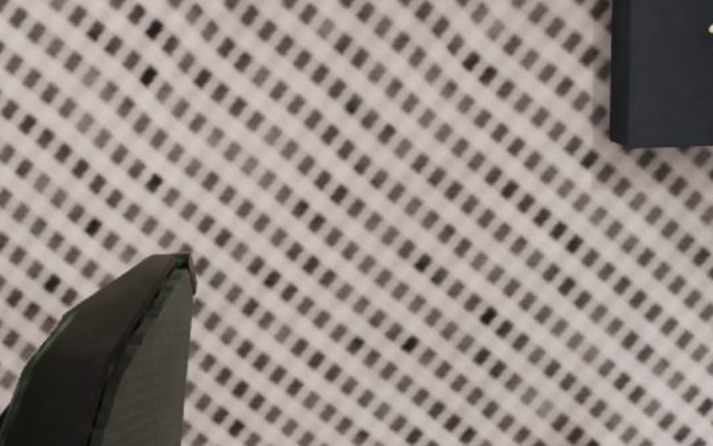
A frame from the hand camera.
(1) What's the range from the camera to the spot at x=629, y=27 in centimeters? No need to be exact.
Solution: 14 cm
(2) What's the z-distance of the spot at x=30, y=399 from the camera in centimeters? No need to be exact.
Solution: 8 cm
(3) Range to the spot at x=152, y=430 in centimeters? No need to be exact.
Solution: 9 cm
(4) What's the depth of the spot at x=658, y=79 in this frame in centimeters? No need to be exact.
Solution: 15 cm
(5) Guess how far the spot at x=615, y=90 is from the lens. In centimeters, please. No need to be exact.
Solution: 15 cm
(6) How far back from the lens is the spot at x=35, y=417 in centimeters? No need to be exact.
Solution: 7 cm
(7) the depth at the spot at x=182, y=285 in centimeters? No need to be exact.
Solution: 10 cm
